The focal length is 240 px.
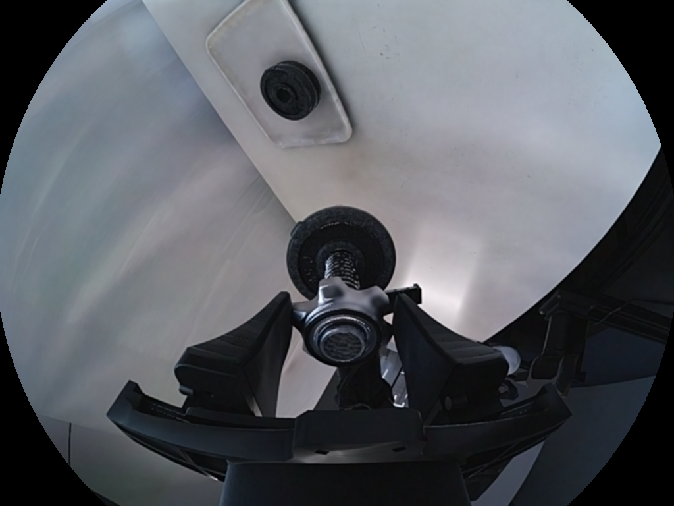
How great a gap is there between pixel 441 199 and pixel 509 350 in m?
0.92

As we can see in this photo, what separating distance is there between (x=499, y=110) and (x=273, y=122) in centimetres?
36.2

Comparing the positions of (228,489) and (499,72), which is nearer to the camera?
(228,489)

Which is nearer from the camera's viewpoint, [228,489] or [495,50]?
[228,489]

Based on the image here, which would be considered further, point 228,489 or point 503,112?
point 503,112

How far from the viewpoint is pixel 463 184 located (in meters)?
0.30

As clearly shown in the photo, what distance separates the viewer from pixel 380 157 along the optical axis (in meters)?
0.34

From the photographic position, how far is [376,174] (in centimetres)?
38.5

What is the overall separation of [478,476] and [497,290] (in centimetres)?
42.0

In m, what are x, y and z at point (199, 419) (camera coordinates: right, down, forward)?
(-0.039, 0.047, 0.046)

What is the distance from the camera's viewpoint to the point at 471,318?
0.72m

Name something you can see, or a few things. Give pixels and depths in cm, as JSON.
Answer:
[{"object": "silver star nut", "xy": [359, 306], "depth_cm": 10.4}, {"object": "silver dumbbell bar", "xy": [342, 340], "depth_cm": 10.3}, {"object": "black plate", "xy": [277, 102], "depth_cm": 29.2}]

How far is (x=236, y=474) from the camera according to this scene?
0.100ft

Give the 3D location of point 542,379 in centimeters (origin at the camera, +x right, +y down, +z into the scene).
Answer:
(40.1, 24.8, 28.8)

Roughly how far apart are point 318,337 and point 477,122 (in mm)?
276

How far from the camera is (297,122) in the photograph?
350mm

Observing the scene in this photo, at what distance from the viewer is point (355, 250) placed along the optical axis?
188mm

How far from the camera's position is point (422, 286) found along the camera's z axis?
0.70 m
